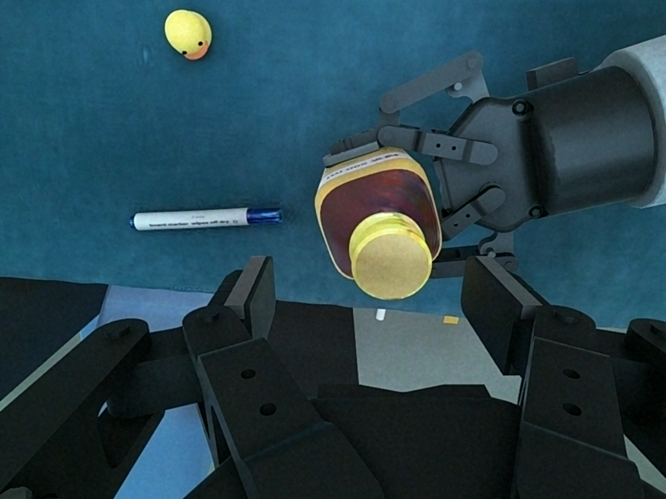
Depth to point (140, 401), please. 84 mm
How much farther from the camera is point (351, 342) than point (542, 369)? 543 mm
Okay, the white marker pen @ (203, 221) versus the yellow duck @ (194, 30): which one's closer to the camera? The yellow duck
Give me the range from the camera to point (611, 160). 187 mm
